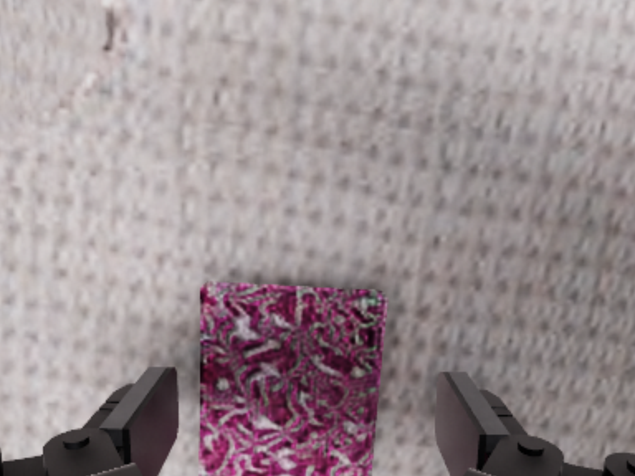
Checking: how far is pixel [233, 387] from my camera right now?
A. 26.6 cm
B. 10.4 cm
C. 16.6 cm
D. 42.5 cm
C
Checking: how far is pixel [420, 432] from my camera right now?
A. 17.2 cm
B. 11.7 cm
A
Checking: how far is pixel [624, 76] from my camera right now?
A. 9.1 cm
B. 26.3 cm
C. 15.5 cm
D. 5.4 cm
C
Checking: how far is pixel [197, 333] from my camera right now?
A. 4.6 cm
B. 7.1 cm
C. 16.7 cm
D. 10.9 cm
C
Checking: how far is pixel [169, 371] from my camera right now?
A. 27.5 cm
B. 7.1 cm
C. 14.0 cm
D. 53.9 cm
C
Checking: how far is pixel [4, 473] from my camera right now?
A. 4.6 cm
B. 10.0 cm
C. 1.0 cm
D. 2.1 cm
B
